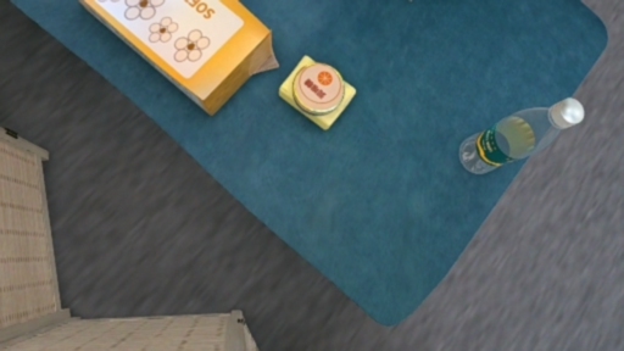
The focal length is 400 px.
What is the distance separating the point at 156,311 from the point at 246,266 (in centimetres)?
29.2

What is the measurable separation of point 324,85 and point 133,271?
3.042 feet

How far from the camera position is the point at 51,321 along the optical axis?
1030mm

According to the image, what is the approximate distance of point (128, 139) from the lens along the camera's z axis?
1258 mm

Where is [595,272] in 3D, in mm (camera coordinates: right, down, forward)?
(1039, 355, 1450)

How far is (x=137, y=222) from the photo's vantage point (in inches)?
47.91

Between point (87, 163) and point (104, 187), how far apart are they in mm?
90

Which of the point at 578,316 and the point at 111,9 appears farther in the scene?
the point at 578,316

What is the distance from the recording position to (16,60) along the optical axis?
1.245 m

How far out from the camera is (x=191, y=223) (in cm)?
124.3

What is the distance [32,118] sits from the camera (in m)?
1.221

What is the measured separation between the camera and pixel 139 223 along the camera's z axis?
1.217 m

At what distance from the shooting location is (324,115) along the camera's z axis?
1.930 ft

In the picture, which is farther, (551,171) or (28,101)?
(551,171)

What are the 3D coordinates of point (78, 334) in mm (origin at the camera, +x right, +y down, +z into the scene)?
(-535, 364, 906)

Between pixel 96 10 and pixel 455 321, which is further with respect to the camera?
pixel 455 321

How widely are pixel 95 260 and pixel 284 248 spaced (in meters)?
0.565
